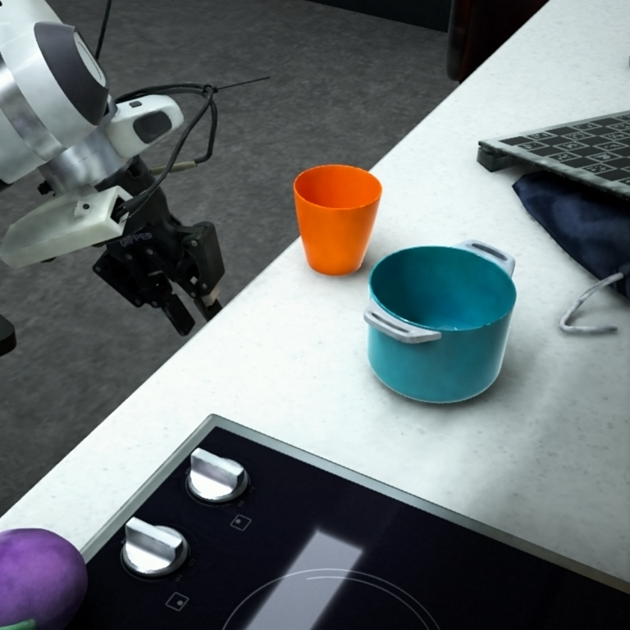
What's the distance to the spot at column 221, row 586 from the camera position? Answer in centimetres.
=> 69.7 cm.
The hob knob at column 221, row 478 to the teal pot at column 435, row 351, how far? Answer in centimetres.
=> 18.4 cm.
Tell me the distance from the viewpoint to the teal pot at column 435, row 351. Answer in centimetres.
=> 81.2 cm.
How far is the calibration board at column 604, row 153 from me, looking through this camera? Answer in centimetres.
=> 109.5 cm.
how far away is the spot at column 461, row 13 from the camera in this shot
Answer in centimetres.
=> 192.2 cm.
distance camera the orange cup at column 348, row 192
Answer in centimetres.
=> 100.5 cm.
Is the hob knob at column 221, row 478 at less than 32 cm from the camera? (Y/N)
=> N.
For this photo, is the spot at column 29, row 484 or the spot at column 274, row 585 closer to the camera?
=> The spot at column 274, row 585.
